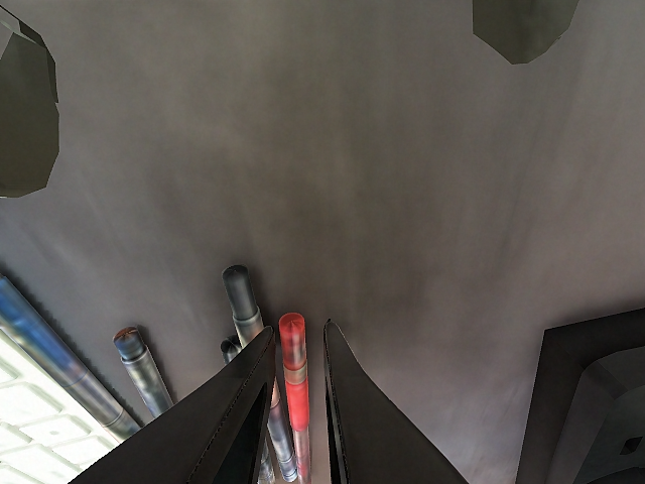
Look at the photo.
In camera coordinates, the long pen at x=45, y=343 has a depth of 90 mm.
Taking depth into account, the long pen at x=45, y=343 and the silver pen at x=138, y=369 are 32 mm apart.
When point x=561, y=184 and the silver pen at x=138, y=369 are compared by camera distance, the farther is the silver pen at x=138, y=369.
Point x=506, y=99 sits 62 mm from the camera.
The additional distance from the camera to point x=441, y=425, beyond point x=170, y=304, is 51 mm.
